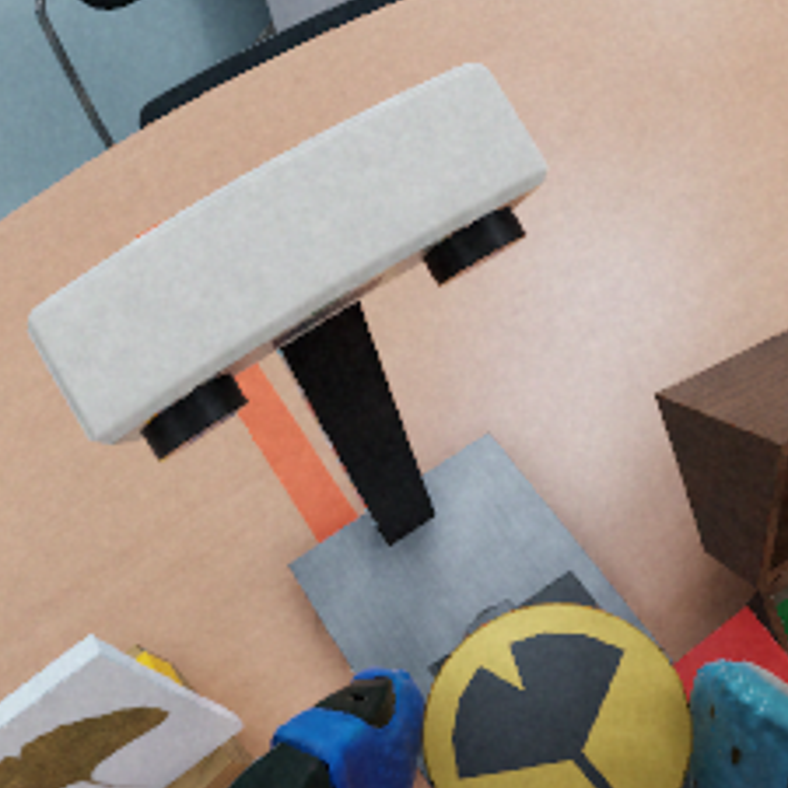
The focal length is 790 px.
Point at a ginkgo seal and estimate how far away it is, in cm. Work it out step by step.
Pixel: (544, 691)
Opposite edges: (421, 735), (693, 735)
Apparent span = 693 - 421 = 272 px
Physical span ~ 4.0 cm
Distance = focal length * physical span / apparent span = 790 * 4.0 / 272 = 11.6 cm
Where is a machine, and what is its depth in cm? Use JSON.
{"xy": [411, 558], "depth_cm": 29.6}
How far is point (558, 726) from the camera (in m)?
0.111
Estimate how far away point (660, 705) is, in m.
0.112
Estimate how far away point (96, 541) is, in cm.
32.0
